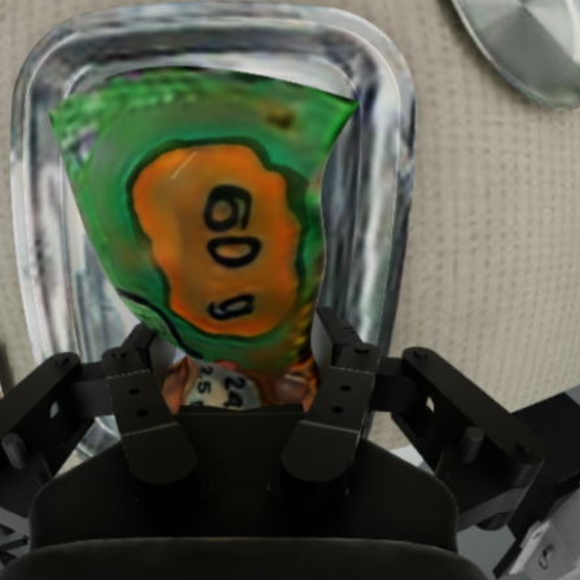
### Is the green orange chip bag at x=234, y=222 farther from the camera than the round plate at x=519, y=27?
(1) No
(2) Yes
1

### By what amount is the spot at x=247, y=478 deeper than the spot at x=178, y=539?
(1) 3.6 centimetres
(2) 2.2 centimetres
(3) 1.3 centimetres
1

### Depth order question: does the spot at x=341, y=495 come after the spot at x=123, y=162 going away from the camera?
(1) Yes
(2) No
2

